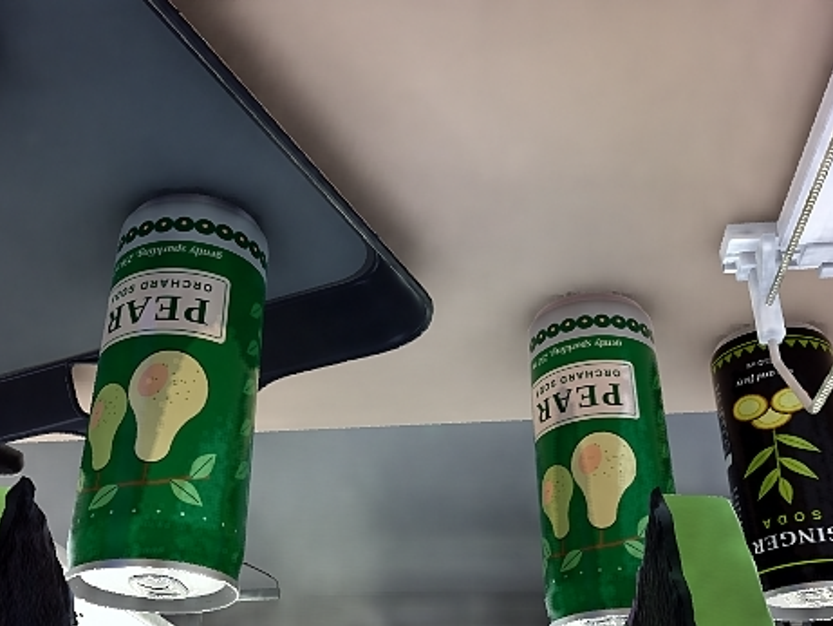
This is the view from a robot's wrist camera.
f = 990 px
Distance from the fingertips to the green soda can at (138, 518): 18.4 centimetres.
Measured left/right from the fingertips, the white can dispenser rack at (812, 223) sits 14.7 centimetres right.
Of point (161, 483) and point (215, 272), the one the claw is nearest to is point (161, 483).
